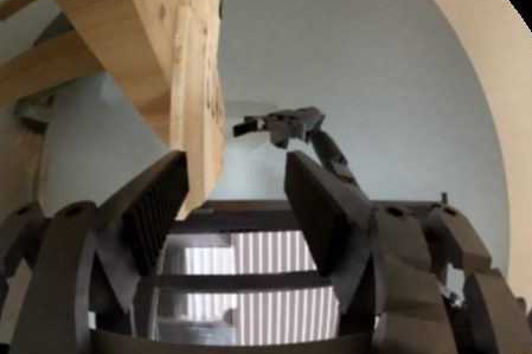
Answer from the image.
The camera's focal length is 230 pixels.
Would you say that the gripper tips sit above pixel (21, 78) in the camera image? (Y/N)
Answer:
N.
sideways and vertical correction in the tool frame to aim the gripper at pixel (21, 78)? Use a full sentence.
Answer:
To center pixel (21, 78) on the tool axis, the gripper moves 36 cm to the left and 13 cm up.
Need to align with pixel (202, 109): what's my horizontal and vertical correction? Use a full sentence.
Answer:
The in-plane displacement between the gripper axis and pixel (202, 109) amounts to 2 cm to the left and 3 cm up.
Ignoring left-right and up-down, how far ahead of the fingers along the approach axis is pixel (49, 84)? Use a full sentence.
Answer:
Projected onto the approach axis, the distance from the fingertips to pixel (49, 84) comes to 22 cm.
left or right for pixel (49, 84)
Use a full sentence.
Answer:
Measured against the claw, pixel (49, 84) lies left.
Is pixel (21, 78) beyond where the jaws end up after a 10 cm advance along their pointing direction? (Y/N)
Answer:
Y
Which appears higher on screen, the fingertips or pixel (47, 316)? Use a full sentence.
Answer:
The fingertips are higher in the photo.
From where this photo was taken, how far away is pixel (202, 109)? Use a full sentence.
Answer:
The distance between the lens and pixel (202, 109) is 12 cm.
